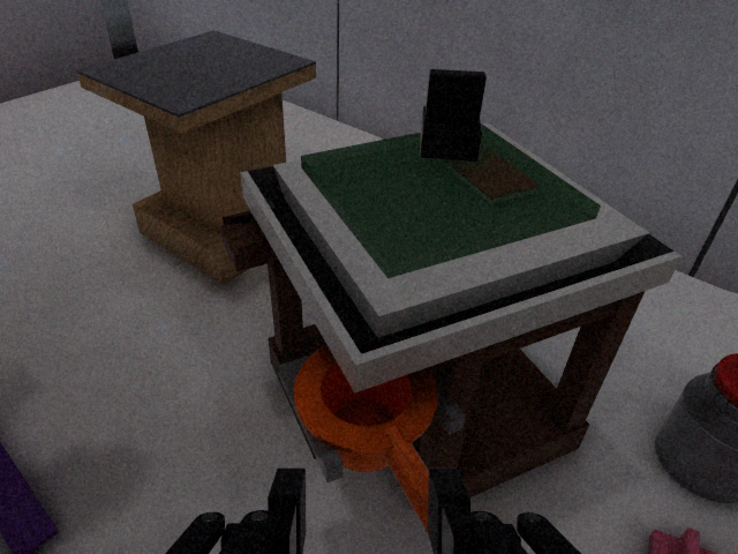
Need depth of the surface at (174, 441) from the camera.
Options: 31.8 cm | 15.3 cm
31.8 cm
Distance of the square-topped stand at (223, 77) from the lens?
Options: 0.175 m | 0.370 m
0.370 m
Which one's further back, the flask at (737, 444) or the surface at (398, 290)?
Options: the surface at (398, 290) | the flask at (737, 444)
the flask at (737, 444)
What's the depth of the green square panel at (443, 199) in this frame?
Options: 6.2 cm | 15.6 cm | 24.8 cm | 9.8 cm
24.8 cm
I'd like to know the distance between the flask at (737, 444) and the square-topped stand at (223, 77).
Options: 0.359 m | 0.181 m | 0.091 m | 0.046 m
0.359 m
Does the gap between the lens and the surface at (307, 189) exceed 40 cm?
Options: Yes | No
No
